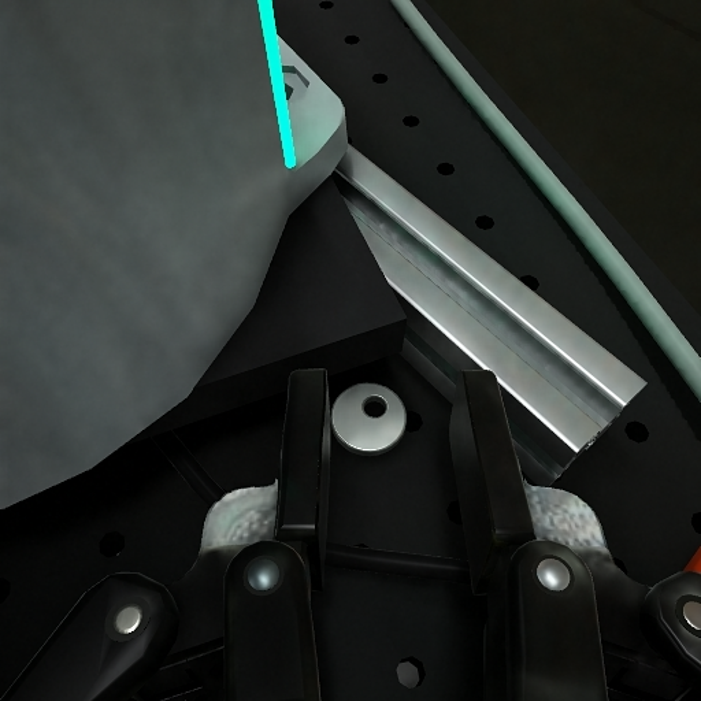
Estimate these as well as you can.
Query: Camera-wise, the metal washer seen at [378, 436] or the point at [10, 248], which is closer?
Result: Should be the point at [10, 248].
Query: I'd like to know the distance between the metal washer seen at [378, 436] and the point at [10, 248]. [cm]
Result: Around 9.2 cm.
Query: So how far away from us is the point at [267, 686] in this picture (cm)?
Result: The point at [267, 686] sits about 7.9 cm away.
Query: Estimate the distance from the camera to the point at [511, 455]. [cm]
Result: Its depth is about 10.8 cm.
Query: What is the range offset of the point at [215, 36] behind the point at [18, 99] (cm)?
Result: About 2.6 cm.
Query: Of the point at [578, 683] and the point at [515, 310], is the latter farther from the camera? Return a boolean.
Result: true
